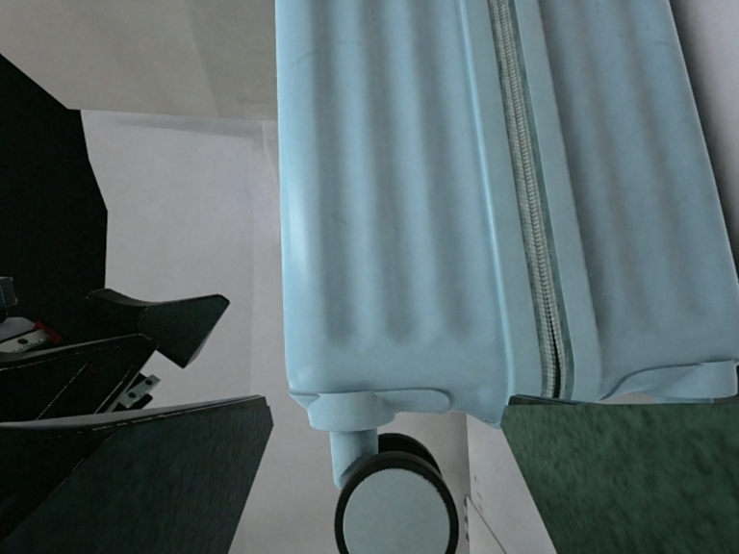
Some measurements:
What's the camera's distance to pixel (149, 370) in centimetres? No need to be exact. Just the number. 82
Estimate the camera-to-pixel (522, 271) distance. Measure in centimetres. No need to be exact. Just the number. 16
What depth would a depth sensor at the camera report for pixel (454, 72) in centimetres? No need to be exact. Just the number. 18
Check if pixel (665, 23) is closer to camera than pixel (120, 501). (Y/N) N.
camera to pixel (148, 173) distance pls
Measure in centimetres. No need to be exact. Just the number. 82
